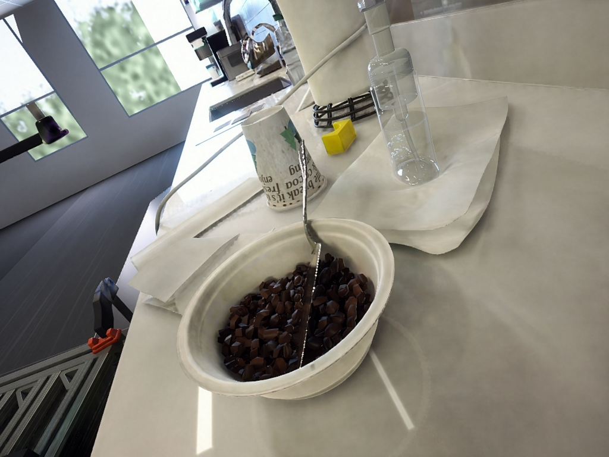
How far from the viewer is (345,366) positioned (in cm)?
20.1

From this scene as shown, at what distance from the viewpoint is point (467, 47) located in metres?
0.577

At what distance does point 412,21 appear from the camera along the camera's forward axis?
0.693m

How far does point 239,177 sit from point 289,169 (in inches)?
9.45

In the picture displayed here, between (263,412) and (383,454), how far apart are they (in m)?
0.083

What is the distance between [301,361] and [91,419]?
13.01 inches

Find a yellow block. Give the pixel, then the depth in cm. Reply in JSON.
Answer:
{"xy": [346, 134], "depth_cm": 55.7}

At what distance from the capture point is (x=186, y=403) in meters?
0.259

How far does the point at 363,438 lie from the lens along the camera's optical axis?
0.626 feet

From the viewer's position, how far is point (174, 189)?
0.591m

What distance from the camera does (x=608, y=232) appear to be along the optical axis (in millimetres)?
238

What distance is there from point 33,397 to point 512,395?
537 millimetres

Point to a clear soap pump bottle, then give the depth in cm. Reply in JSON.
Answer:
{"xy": [417, 163], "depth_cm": 36.6}

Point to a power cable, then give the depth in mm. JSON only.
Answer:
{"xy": [183, 183], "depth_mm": 592}

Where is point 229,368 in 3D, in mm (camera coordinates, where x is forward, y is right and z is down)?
(227, -49, 91)

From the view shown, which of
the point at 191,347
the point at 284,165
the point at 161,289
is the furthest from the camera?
the point at 284,165

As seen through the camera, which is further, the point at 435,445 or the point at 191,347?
the point at 191,347

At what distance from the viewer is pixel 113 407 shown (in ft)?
0.935

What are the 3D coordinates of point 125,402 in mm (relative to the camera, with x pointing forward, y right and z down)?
(284, -147, 143)

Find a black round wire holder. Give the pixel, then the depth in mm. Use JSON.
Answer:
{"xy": [330, 109], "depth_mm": 652}

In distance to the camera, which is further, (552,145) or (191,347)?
(552,145)
